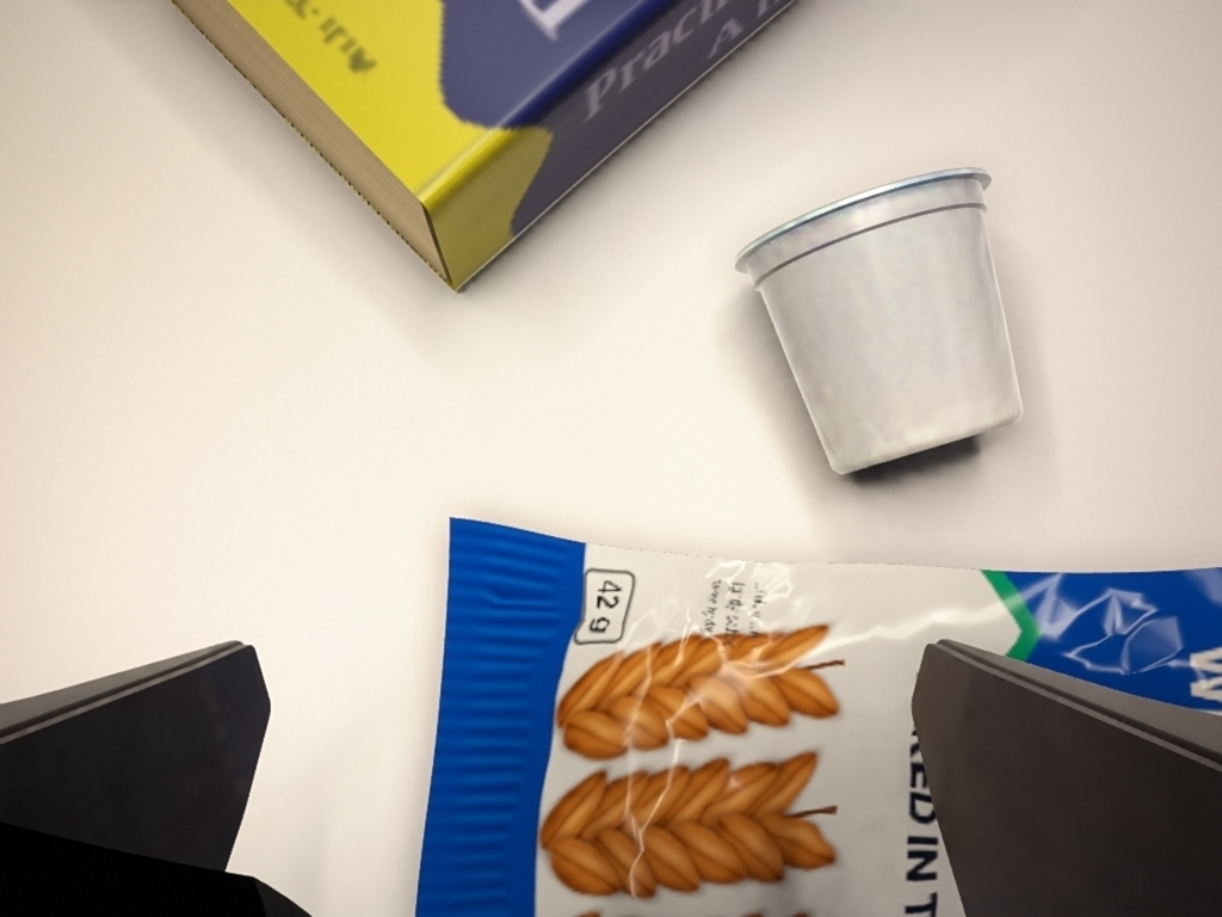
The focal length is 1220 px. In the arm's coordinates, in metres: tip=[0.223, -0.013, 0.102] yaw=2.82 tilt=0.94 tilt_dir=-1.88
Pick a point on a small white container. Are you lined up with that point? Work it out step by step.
Small white container: pixel (915, 354)
Spot straight below the gripper: (601, 694)
Gap right in the picture ≈ 0.054 m
Gap up in the picture ≈ 0.058 m
Picture right, in the arm's axes = (cos(yaw), sin(yaw)) = (cos(2.82), sin(2.82)) = (-0.949, 0.316)
Picture up, in the arm's axes = (-sin(yaw), cos(yaw)) = (-0.316, -0.949)
Move = gap right × picture right + gap up × picture up = 0.054 × (-0.949, 0.316) + 0.058 × (-0.316, -0.949) = (-0.070, -0.038) m
Goal = tip + move = (0.223, -0.013) + (-0.070, -0.038) = (0.153, -0.051) m
Length of the move = √((-0.070)² + (-0.038)²) = 0.080 m
Lined up (within 0.02 m)? 0.080 ≥ 0.02, so no
